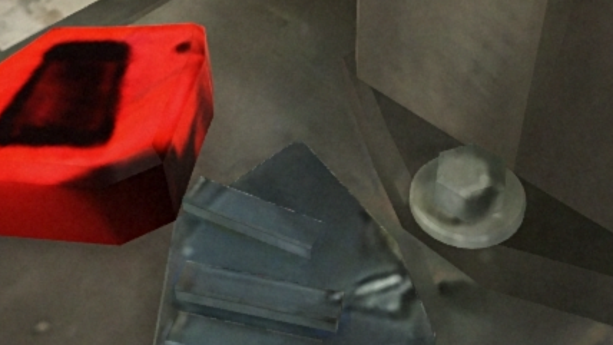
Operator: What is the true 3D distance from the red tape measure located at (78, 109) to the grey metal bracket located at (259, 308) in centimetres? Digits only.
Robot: 7.7
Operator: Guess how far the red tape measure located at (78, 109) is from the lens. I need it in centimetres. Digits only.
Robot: 26.1
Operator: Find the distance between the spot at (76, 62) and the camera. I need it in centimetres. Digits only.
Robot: 27.6
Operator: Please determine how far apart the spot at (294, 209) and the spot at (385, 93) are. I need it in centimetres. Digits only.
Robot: 4.8
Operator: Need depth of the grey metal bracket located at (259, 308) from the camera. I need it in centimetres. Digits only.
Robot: 23.9
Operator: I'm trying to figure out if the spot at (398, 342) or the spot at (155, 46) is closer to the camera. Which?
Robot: spot at (398, 342)
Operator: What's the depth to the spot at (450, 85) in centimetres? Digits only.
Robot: 25.9
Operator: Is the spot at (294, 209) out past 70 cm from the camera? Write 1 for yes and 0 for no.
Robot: 0
